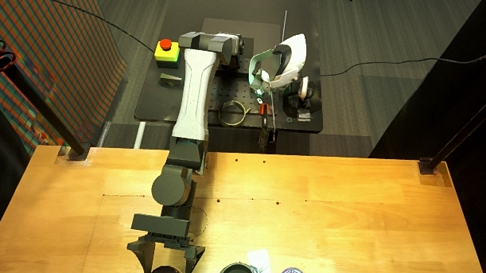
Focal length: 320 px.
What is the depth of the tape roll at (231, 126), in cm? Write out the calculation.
Actual size ~ 8.9 cm
Opposite edges: (226, 127), (238, 102)
Size in the image = sqrt((238 - 226)**2 + (127 - 102)**2) = 28 px
Depth = focal length * actual size / size in the image = 320 * 8.9 / 28 = 101.7 cm
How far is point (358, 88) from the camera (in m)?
2.310
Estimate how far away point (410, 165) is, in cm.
96.7
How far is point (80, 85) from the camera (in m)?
1.562
